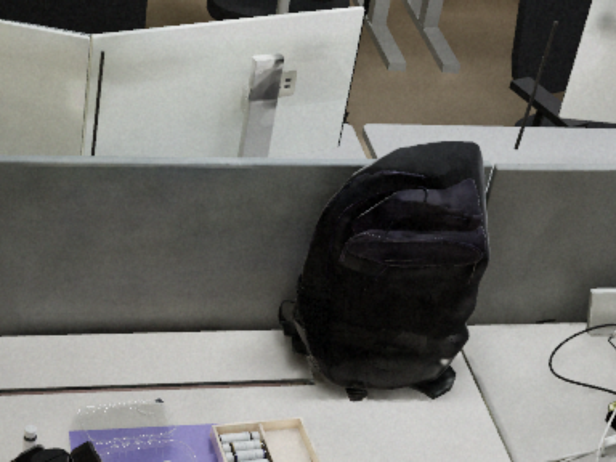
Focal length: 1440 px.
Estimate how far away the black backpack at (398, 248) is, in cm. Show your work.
Real size ≈ 53.7 cm
Opposite edges: (348, 399), (434, 142)
Apparent size = √((434 − 348)² + (399 − 142)²) = 271 px
Distance from the camera = focal length × real size ÷ apparent size = 1440 × 53.7 ÷ 271 = 285.3 cm
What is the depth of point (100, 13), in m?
3.929
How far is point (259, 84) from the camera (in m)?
3.067
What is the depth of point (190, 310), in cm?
292.9
